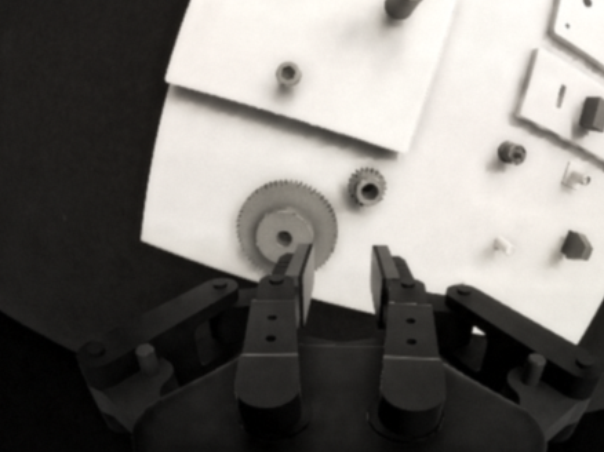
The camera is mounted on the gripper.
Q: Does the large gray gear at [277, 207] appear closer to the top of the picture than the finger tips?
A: Yes.
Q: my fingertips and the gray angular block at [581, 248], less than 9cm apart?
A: no
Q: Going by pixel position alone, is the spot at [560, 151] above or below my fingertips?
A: The spot at [560, 151] appears above the fingertips in the image.
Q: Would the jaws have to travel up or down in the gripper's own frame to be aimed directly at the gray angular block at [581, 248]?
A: In the gripper's frame, pointing straight at the gray angular block at [581, 248] requires the gripper to move down.
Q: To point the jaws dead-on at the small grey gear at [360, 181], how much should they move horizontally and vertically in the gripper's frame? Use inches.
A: To line the gripper up with the small grey gear at [360, 181] in its own frame, it should move 0.4in right and 1.2in up.
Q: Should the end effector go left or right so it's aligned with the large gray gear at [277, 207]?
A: Looks like left.
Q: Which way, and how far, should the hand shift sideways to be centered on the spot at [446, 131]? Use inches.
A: 2.5in right to line up with the spot at [446, 131].
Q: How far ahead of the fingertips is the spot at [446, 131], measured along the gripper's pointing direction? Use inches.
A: It's 2.7in.
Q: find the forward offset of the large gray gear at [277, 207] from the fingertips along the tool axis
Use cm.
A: The large gray gear at [277, 207] is 5.6cm ahead.
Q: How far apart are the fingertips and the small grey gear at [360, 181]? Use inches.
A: approx 2.3in
